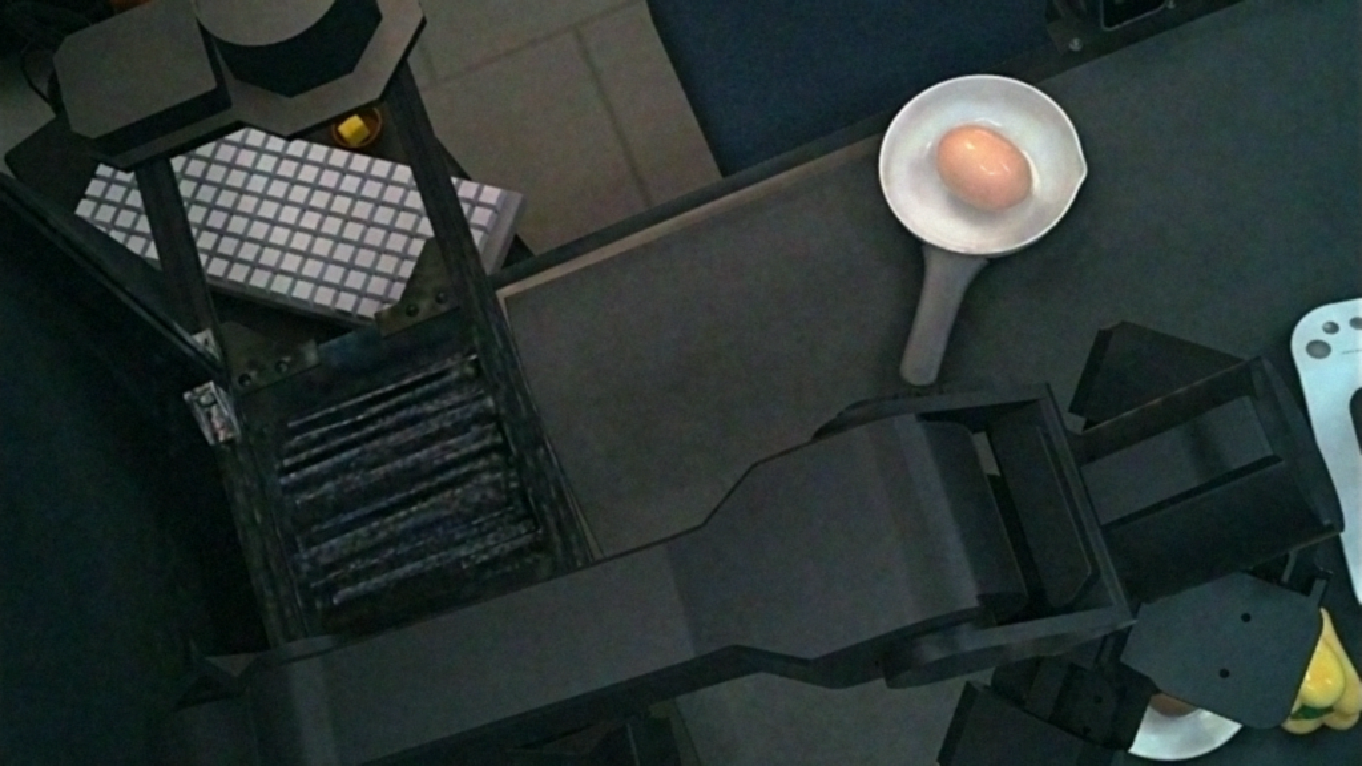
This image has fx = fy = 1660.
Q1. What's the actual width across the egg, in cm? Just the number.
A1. 6.0

